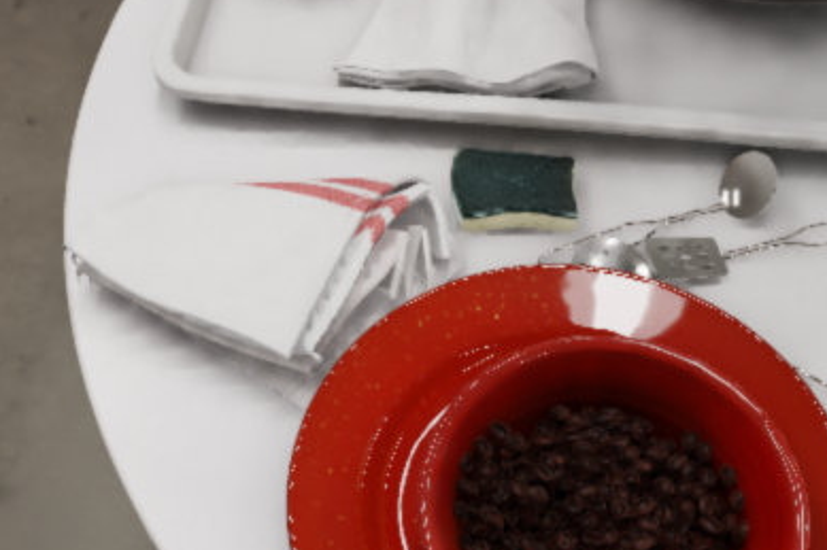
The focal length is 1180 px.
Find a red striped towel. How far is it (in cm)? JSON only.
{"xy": [271, 272], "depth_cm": 60.2}
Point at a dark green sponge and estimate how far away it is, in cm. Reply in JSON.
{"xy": [521, 194], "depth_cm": 64.1}
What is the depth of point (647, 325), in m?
0.591
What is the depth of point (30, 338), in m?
1.544
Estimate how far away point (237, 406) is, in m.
0.616
